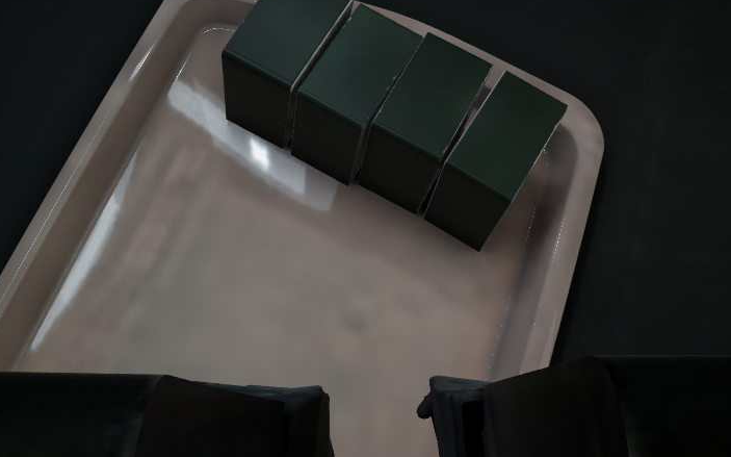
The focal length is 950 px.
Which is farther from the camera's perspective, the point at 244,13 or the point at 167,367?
the point at 244,13

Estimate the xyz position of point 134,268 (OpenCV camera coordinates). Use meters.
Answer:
(-0.067, 0.011, 0.276)

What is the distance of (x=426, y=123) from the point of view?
26.5 centimetres

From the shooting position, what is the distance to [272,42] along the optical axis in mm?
269

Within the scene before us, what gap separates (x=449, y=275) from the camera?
11.31 inches

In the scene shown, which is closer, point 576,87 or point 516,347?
point 516,347

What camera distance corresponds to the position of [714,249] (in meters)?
0.306

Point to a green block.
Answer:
[395,153]

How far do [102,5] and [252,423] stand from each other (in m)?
0.262

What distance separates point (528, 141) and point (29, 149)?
5.92 inches

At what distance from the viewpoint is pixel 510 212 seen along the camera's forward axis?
29.9cm

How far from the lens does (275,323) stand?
272 mm

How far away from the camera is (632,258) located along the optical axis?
301 mm

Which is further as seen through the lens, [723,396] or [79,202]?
[79,202]

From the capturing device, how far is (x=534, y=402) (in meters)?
0.068

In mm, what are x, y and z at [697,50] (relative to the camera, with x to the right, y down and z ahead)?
(119, -64, 339)

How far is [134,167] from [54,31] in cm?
5.7

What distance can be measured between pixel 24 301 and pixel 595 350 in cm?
16.7
